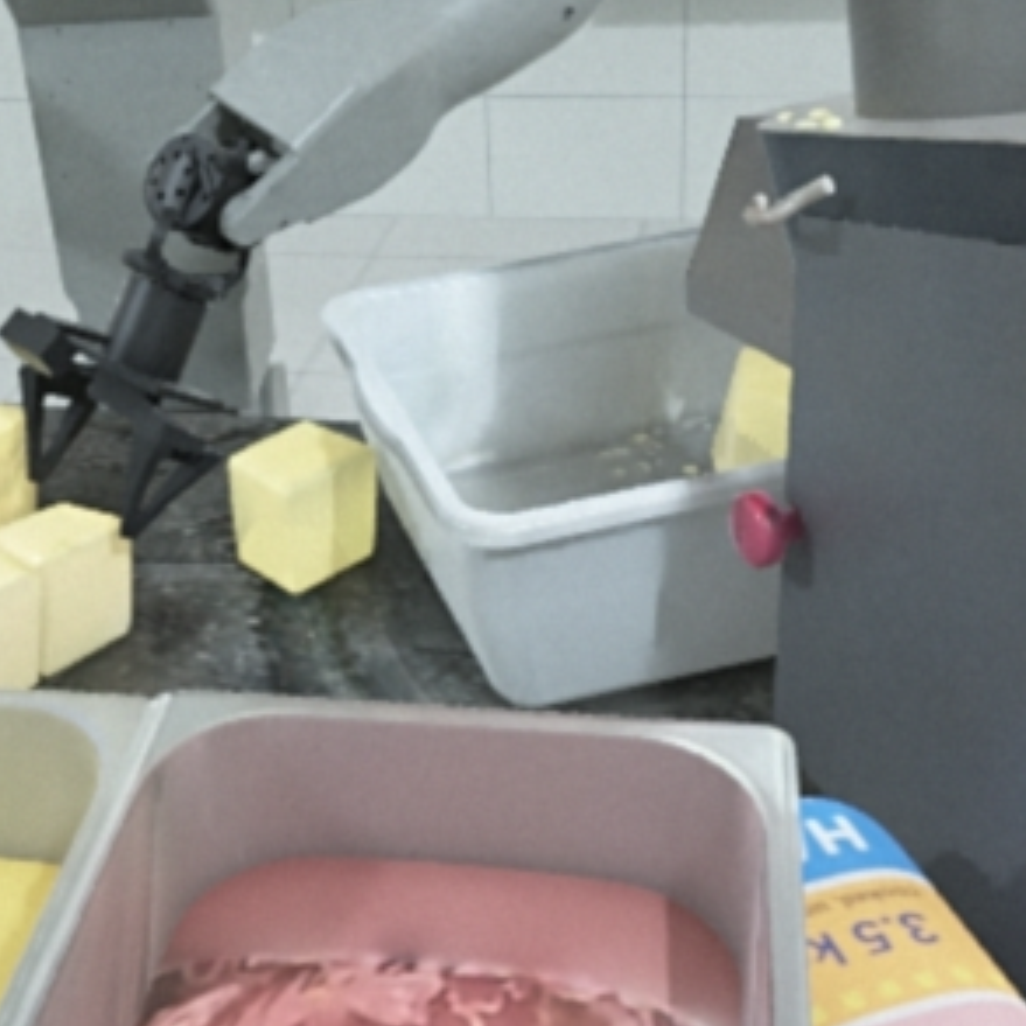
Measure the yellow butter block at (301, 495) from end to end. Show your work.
Actual size ≈ 11.8 cm
Edge pixels: (301, 423), (301, 590)
Size in the image = 590 - 423 = 167 px
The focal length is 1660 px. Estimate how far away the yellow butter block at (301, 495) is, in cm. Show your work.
Distance from the camera = focal length × actual size / size in the image = 1660 × 11.8 / 167 = 117.3 cm
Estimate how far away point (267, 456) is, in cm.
114.1
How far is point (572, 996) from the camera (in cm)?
63.6
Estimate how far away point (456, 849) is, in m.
0.712
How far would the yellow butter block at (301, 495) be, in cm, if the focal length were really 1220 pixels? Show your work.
Distance from the camera = focal length × actual size / size in the image = 1220 × 11.8 / 167 = 86.2 cm
